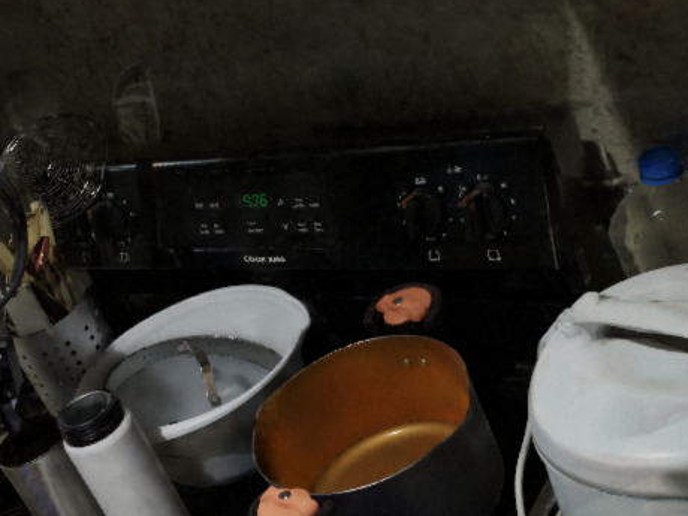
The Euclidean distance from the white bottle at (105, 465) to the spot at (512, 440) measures 0.42 m.
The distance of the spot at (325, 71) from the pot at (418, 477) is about 0.53 m.
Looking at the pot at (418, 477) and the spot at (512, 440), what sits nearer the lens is the pot at (418, 477).
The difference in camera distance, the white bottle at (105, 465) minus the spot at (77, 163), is -0.40 m.
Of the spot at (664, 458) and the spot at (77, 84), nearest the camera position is the spot at (664, 458).
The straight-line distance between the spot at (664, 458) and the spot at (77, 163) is 0.95 m.
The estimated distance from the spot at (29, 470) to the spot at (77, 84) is 0.62 m.
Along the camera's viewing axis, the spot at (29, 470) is 1.25 m out.
